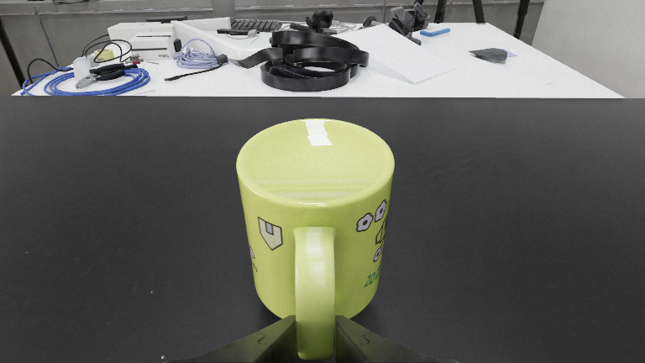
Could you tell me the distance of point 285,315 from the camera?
0.215 meters

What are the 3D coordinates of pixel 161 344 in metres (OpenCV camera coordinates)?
(-0.109, 0.110, 0.244)

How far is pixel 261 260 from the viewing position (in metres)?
0.199

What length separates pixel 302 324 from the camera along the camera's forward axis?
0.154 m

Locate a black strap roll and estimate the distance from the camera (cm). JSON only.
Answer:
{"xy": [291, 44], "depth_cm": 75.4}

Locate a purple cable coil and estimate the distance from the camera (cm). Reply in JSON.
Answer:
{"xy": [177, 56], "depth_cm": 93.0}

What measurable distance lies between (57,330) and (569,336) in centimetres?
35.5

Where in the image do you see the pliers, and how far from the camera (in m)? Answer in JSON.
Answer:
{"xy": [93, 78], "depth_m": 0.780}

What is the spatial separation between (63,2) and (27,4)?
0.196m

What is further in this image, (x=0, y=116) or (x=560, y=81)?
(x=560, y=81)

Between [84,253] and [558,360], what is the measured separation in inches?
14.74

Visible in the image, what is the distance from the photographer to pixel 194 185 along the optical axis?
0.405m

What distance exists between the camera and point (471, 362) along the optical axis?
0.232 m

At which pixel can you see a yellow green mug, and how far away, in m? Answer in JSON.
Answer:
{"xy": [332, 164], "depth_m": 0.189}

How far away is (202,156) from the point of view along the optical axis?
460mm

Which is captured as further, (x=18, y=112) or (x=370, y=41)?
(x=370, y=41)

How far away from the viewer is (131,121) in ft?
1.814

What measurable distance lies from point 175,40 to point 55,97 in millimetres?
430

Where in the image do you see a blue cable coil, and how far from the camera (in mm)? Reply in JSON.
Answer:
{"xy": [128, 87], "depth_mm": 751}

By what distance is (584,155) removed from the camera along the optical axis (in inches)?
18.00

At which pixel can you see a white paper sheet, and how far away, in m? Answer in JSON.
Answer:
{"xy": [416, 60], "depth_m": 0.860}

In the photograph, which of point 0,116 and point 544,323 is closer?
point 544,323

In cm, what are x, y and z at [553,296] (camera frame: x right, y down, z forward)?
(17.6, 8.7, 27.5)
